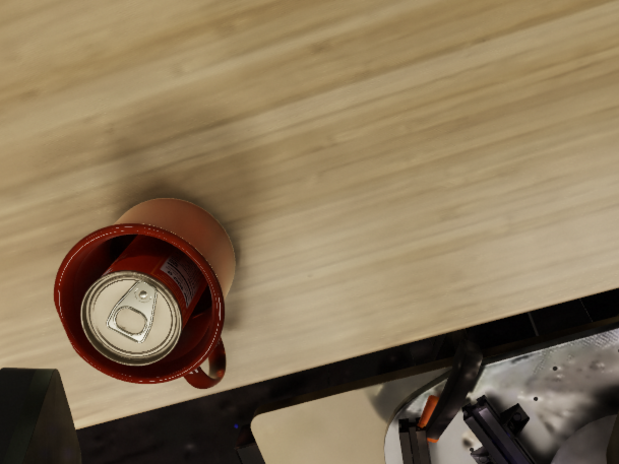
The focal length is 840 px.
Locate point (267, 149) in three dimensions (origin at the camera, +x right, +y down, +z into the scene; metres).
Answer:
(-0.024, -0.048, 0.492)

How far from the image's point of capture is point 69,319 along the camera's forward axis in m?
0.454

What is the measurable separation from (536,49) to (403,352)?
1243 mm

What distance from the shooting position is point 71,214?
1.693ft

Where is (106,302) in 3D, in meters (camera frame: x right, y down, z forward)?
(-0.106, 0.036, 0.437)

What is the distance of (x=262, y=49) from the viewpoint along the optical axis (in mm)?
474

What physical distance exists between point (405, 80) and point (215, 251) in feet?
0.472

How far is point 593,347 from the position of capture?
75.9 cm

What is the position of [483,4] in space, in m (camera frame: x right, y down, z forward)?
(0.095, -0.124, 0.456)

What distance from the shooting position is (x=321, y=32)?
468 millimetres

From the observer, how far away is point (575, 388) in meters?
0.772

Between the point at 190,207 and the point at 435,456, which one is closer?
the point at 190,207

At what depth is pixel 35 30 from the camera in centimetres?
48.2

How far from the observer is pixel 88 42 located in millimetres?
482

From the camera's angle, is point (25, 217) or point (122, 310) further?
point (25, 217)

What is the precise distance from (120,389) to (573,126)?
32.8 cm

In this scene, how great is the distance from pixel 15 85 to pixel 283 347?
0.742 feet

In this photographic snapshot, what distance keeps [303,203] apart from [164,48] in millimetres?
120

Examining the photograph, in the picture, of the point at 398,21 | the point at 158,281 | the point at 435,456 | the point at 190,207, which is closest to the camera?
the point at 158,281

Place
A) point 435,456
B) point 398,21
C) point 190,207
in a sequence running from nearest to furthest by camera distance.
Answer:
point 398,21
point 190,207
point 435,456

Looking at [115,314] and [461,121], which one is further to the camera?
[461,121]

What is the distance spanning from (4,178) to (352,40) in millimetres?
227

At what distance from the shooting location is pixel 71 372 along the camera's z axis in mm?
551
